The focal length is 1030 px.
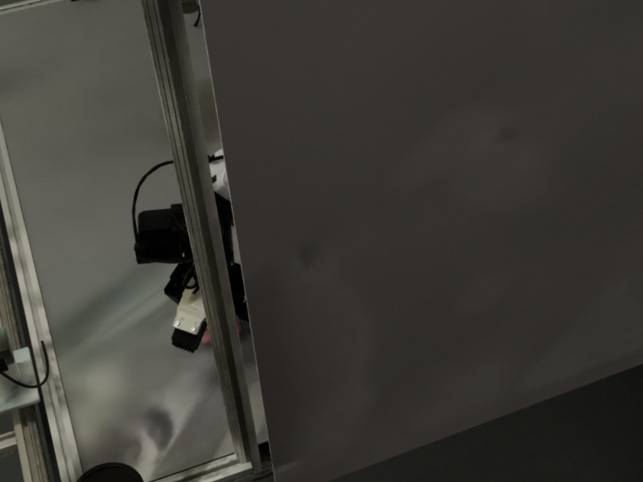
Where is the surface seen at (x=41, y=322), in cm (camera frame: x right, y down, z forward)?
(-42.1, 12.3, 156.6)

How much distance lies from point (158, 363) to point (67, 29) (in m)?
0.865

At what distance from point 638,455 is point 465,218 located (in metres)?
1.306

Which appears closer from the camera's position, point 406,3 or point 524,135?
point 406,3

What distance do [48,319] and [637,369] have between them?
4.639ft

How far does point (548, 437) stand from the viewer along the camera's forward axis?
2273 millimetres

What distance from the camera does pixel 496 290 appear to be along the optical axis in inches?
50.01

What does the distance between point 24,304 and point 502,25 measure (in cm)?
93.5

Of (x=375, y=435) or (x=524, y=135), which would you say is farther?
(x=375, y=435)

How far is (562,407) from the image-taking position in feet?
7.621

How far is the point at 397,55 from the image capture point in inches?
37.01

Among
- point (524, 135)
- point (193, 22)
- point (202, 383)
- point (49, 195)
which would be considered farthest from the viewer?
point (193, 22)

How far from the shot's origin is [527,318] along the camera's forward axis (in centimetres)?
134.3

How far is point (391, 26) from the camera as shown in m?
0.913

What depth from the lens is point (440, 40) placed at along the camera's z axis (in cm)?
94.6

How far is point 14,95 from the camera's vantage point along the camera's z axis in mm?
1936

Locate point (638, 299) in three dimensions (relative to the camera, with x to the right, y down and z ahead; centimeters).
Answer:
(43.8, 8.0, 141.5)

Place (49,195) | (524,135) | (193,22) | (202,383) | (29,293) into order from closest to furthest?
(524,135) < (202,383) < (29,293) < (49,195) < (193,22)

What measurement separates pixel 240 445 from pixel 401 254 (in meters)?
0.382

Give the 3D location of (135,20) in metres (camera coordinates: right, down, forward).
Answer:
(-0.373, -0.444, 2.080)

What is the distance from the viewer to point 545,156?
1122 millimetres

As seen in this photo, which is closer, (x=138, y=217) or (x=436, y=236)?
(x=436, y=236)

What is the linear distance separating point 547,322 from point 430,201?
1.172ft
